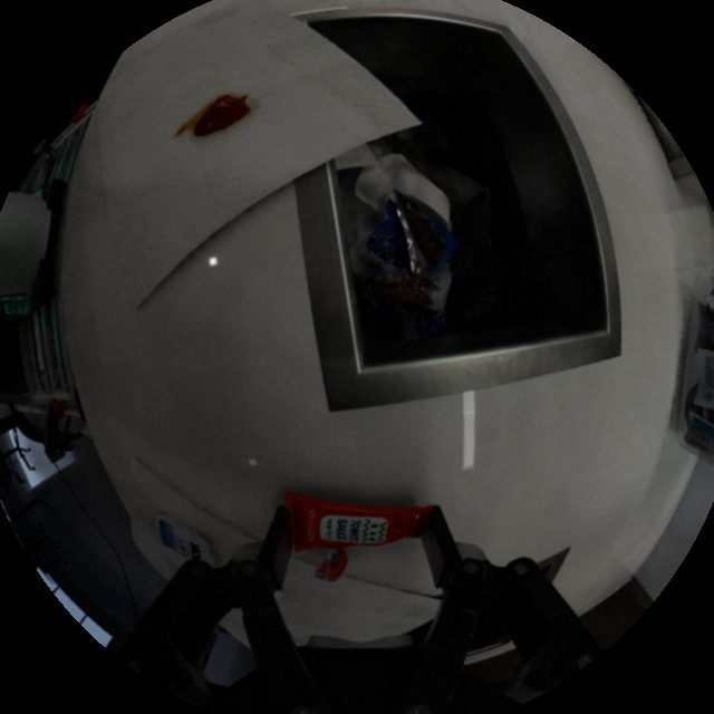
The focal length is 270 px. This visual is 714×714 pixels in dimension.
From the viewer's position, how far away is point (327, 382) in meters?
0.12

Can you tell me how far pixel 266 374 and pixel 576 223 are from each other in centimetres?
20.6

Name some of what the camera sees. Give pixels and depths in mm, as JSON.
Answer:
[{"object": "red sachet", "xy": [375, 526], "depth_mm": 107}, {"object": "blue white wipe sachet", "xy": [189, 548], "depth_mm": 133}, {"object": "paper sheet", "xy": [198, 119], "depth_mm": 91}]

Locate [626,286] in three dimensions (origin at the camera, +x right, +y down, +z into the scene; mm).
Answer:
(178, -47, 105)

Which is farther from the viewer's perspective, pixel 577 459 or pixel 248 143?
pixel 577 459

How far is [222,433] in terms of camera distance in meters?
0.12

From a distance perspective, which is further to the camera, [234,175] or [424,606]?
[424,606]

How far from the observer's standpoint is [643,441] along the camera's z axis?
125 millimetres

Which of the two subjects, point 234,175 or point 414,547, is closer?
point 234,175

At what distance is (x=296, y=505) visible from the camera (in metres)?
0.11

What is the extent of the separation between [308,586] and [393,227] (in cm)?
33.1

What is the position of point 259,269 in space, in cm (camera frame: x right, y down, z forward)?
(-4.4, -3.9, 10.9)

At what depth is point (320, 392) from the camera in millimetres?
118

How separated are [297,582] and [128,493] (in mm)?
150

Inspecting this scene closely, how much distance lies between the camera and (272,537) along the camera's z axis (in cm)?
8.8

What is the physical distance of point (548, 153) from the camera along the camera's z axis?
111 mm

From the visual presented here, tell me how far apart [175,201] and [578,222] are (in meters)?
0.24

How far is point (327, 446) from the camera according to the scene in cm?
12.3
